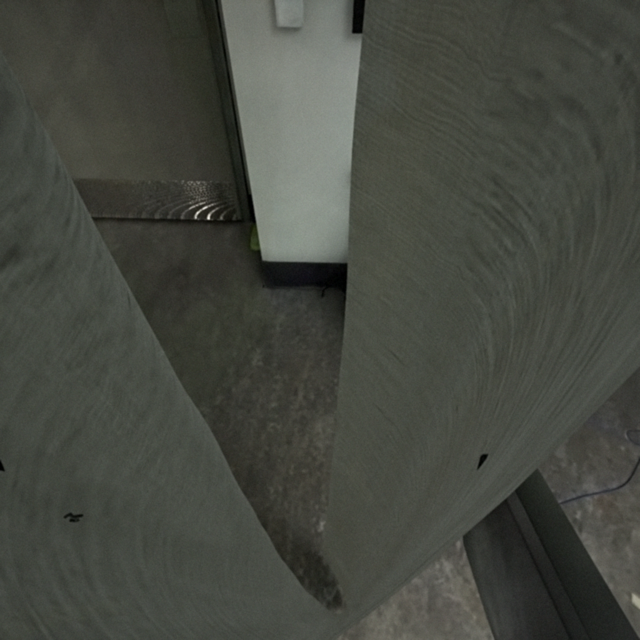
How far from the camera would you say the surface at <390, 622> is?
118.8 cm
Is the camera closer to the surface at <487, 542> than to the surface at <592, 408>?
no
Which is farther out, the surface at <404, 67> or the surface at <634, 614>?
the surface at <634, 614>
